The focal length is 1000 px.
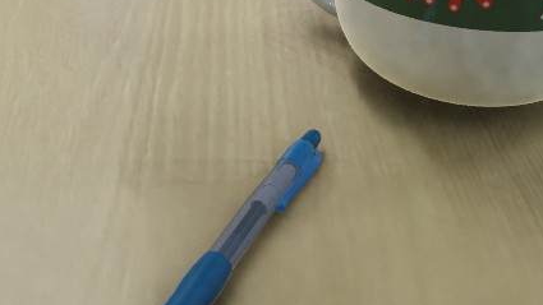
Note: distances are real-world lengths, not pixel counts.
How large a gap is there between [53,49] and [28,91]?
0.129 feet

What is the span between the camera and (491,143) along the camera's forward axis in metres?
0.386

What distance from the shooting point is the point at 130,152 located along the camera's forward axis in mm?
373

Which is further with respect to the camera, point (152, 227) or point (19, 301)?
point (152, 227)

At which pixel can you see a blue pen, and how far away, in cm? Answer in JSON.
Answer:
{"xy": [201, 287], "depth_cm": 29.3}

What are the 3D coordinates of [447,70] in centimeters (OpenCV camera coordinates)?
(6.5, -3.0, 37.5)

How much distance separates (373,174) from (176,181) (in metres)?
0.071

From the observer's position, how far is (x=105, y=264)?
0.317m

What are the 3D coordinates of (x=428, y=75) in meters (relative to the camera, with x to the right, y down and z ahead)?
(0.059, -0.029, 0.381)

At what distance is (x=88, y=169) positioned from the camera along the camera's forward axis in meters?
0.363

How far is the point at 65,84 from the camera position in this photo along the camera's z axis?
41.6 centimetres

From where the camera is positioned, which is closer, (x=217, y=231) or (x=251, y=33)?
(x=217, y=231)

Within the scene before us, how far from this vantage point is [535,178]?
0.367 m

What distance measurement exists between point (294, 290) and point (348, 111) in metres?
0.113

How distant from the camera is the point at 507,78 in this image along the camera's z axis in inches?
14.68

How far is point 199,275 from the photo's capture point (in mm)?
297

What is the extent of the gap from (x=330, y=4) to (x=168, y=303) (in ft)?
0.668

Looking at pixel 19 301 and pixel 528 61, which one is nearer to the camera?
pixel 19 301
